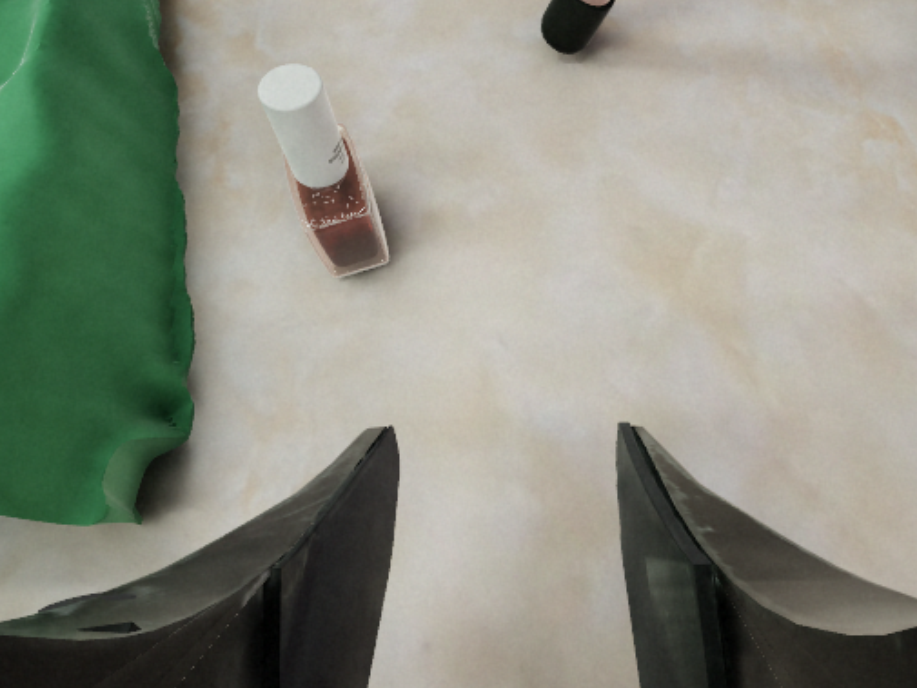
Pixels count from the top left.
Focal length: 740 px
Operator: Could you estimate how far the small bottle at (340, 238) is from the fingertips of the gripper, in mm?
Robot: Approximately 92 mm
Operator: To get my fingers lined up with the white nail polish cap at (309, 124), which way and how far do I move sideways, in mm?
Robot: Left 49 mm
Operator: left or right of the gripper, point (120, 33)?
Robot: Left
Operator: teleop check: sideways distance from claw to point (318, 451), in mm?
Robot: Left 55 mm
Operator: Find the depth of the white nail polish cap at (309, 124). I need it in mm.
Robot: Approximately 183 mm
